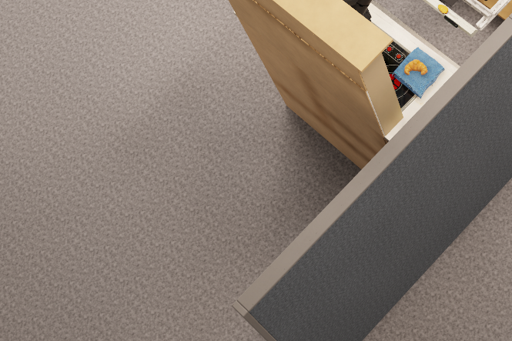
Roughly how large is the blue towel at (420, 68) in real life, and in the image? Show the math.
Real span ≈ 10.7 cm
Edges: (406, 86), (430, 57)
Span in pixels = √((430 - 406)² + (86 - 57)²) = 38 px
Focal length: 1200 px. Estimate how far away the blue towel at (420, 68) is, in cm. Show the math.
Depth = focal length × real span / span in pixels = 1200 × 10.7 / 38 = 337.9 cm
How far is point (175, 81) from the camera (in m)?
4.230
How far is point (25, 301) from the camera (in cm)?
395.1
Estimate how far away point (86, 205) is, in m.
4.071
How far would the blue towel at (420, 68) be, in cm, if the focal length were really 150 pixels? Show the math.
Depth = focal length × real span / span in pixels = 150 × 10.7 / 38 = 42.2 cm
